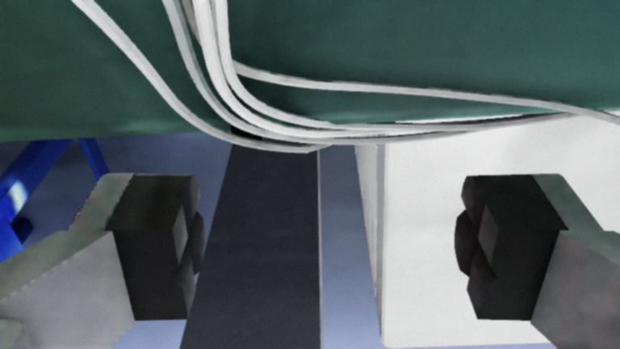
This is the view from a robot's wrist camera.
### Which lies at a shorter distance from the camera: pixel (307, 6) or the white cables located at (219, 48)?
the white cables located at (219, 48)

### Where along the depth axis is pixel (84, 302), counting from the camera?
7.1 centimetres

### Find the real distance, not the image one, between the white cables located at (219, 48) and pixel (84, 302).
11.9 centimetres

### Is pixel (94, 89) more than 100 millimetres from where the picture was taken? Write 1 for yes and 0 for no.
1

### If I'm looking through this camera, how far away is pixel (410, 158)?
46.3 centimetres

